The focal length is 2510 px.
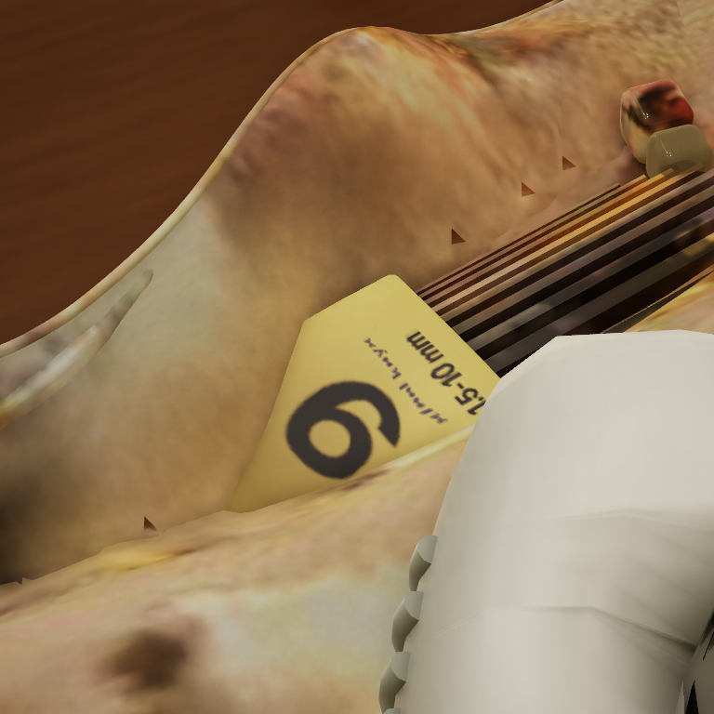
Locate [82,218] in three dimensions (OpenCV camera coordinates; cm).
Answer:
(-6.3, -3.2, 58.0)

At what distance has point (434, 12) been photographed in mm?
620

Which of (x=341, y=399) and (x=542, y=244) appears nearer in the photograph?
(x=341, y=399)

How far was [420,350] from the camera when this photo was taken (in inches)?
20.58

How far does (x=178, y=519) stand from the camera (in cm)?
49.6

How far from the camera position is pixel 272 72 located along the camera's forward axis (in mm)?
609

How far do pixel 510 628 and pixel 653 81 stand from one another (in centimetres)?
22.2

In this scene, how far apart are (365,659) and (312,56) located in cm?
14.7

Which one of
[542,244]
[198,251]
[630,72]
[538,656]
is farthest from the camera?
[630,72]

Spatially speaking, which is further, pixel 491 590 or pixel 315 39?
pixel 315 39

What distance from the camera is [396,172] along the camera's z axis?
0.556m

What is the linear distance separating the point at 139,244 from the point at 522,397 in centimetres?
16.1

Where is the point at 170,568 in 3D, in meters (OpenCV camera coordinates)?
(-0.035, 0.040, 0.471)

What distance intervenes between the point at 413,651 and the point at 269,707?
0.176ft

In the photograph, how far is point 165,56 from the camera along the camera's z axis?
61.5 cm

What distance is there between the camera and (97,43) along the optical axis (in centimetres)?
61.9

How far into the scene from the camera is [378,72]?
1.833ft
